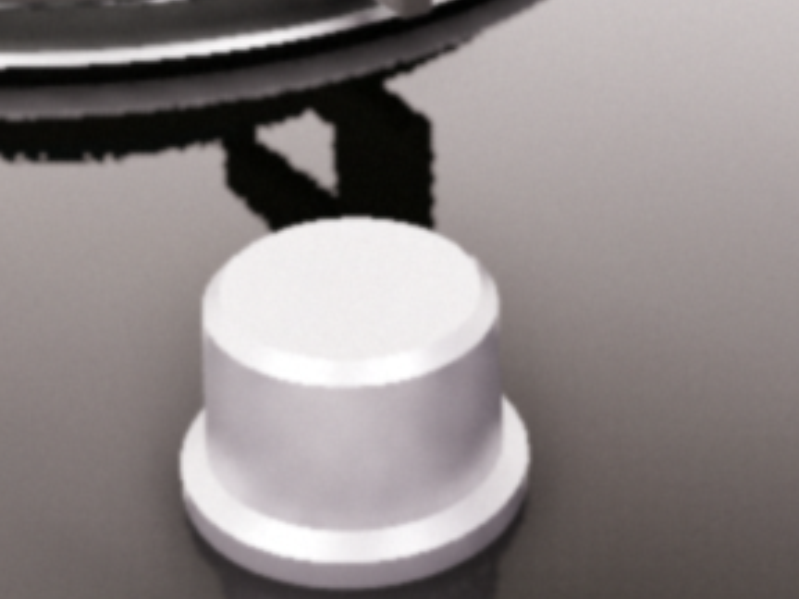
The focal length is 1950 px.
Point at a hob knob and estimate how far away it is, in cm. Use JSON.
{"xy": [353, 348], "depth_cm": 21.3}
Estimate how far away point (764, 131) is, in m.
0.317
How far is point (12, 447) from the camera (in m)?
0.238
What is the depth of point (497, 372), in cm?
22.8
